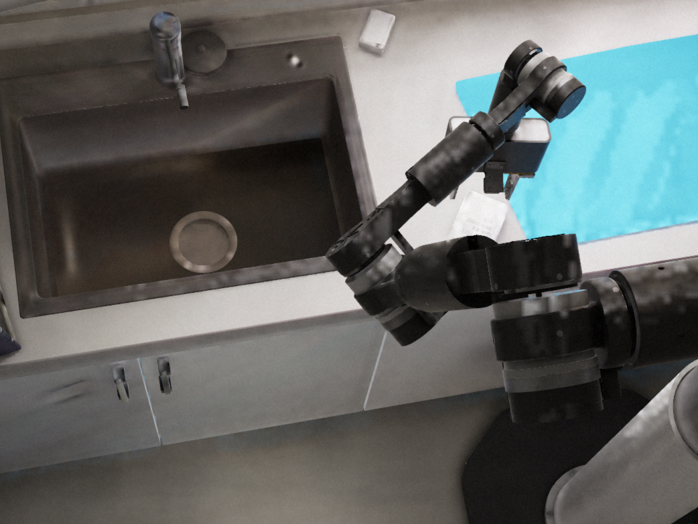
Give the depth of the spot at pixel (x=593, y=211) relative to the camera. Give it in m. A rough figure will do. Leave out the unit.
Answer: 2.0
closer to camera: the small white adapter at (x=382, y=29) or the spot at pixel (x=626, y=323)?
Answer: spot at pixel (x=626, y=323)
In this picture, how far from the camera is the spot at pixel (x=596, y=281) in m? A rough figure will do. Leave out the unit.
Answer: 1.3
